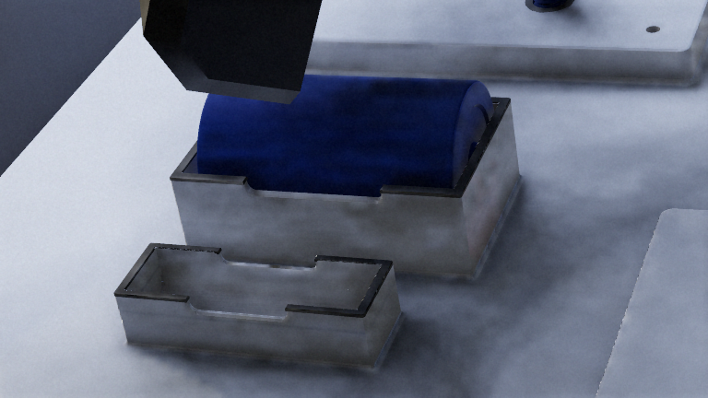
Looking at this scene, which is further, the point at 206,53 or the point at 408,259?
the point at 408,259

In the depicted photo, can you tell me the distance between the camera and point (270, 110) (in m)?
0.38

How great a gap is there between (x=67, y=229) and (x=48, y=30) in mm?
121

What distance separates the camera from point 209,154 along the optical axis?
0.39 meters

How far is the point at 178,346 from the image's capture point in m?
0.37

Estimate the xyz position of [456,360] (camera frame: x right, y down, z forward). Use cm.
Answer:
(2.0, 3.2, 35.3)

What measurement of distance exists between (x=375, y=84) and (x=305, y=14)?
0.08 meters

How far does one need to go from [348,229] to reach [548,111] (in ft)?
0.24

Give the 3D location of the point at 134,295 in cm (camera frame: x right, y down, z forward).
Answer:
(-4.4, 1.9, 36.6)

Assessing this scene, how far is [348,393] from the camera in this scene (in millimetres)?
350

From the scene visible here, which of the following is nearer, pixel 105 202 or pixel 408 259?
pixel 408 259

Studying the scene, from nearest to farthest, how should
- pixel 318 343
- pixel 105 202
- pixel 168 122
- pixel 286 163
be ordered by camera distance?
pixel 318 343, pixel 286 163, pixel 105 202, pixel 168 122

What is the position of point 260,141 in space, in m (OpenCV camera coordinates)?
(-0.020, -0.012, 0.383)

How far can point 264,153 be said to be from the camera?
383 millimetres

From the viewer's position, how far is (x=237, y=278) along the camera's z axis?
0.38 meters

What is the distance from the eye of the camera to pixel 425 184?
371 millimetres

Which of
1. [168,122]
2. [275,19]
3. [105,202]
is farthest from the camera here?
[168,122]

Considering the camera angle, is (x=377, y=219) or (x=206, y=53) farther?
(x=377, y=219)

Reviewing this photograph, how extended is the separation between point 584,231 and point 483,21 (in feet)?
0.28

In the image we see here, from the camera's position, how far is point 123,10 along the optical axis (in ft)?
1.72

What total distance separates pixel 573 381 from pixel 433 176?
0.05 metres

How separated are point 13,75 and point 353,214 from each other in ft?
0.52

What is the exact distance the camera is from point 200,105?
0.46 m
